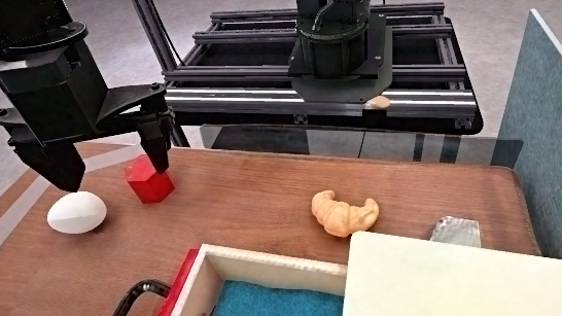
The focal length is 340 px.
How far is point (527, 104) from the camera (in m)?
0.37
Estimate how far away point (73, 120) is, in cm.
18.3
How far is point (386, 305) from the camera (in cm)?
18.0
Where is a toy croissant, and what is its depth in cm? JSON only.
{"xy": [356, 219], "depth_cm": 31.6}
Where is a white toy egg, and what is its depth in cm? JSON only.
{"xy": [78, 215], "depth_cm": 34.1}
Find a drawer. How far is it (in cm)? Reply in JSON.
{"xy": [204, 267], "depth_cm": 23.2}
